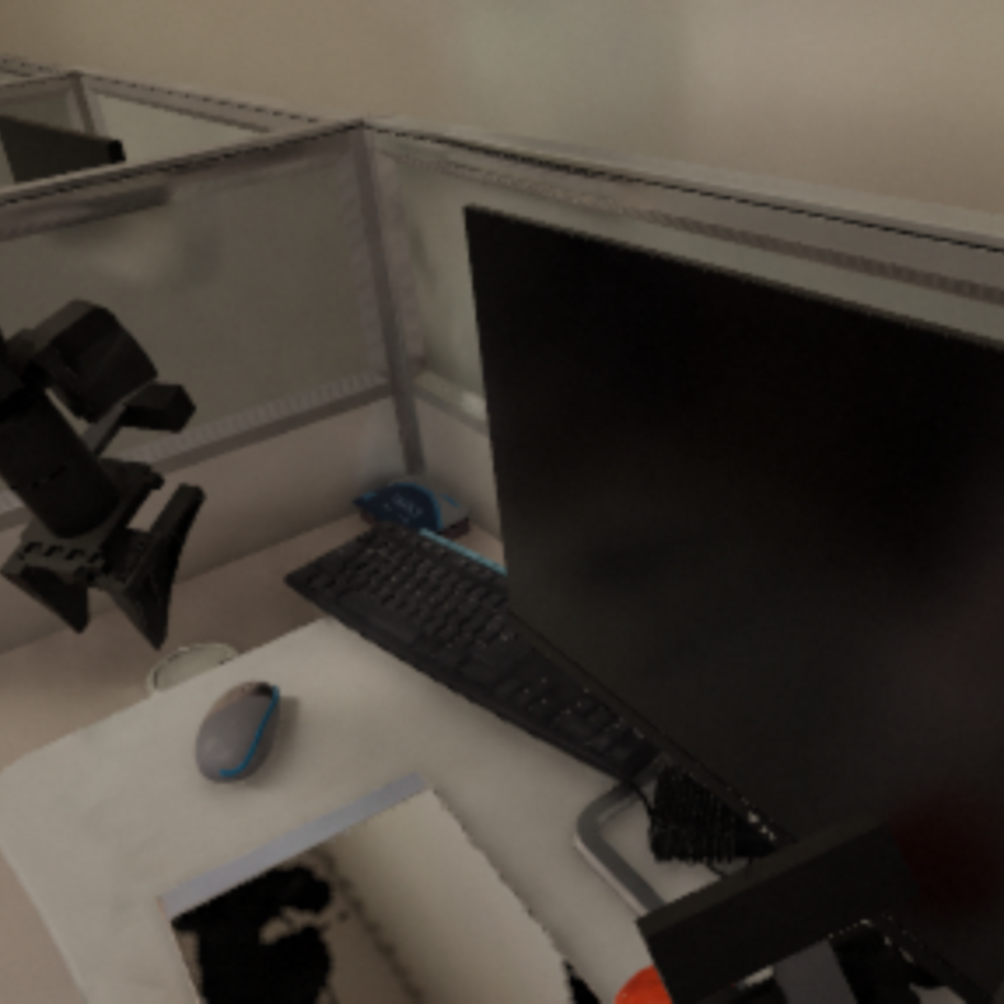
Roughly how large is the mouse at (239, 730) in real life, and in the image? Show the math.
Physical size ≈ 9.4 cm
Endpoints: (213, 783), (264, 682)
Size in pixels = √((264 − 213)² + (783 − 682)²) = 113 px
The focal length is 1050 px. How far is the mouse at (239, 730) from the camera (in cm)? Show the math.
Distance from the camera = focal length × physical size ÷ size in pixels = 1050 × 9.4 ÷ 113 = 87.3 cm
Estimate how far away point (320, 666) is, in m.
0.929
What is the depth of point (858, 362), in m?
0.428
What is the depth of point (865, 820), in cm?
36.5
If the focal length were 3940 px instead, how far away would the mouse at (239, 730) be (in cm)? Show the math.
Distance from the camera = focal length × physical size ÷ size in pixels = 3940 × 9.4 ÷ 113 = 327.8 cm
